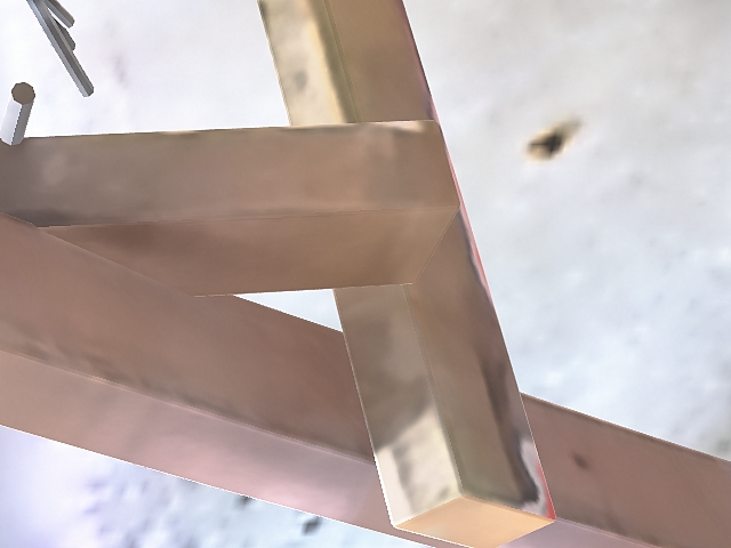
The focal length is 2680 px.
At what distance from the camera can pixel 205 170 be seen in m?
0.895

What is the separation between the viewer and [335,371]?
941 millimetres

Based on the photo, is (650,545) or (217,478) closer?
(217,478)

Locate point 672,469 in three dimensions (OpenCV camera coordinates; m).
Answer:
(0.122, 0.078, 1.066)

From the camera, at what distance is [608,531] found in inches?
39.51

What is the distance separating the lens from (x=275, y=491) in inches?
36.16

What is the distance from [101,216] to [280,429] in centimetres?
9.4

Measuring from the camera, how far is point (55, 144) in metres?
0.891

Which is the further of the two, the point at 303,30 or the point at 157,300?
the point at 303,30

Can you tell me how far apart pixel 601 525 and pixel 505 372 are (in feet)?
0.273

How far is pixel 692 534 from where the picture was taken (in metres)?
1.045

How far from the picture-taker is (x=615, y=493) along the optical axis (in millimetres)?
1024

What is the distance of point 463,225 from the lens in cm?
99.3

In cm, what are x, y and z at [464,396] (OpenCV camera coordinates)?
(3.4, 4.2, 92.8)

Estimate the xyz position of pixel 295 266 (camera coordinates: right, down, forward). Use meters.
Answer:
(-0.024, -0.003, 0.908)

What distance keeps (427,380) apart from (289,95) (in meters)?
0.141

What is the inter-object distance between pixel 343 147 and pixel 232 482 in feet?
0.392

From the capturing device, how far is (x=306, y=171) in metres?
0.902

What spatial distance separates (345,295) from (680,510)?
184 millimetres

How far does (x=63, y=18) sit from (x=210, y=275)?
1.491ft

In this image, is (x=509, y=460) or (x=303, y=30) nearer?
(x=509, y=460)
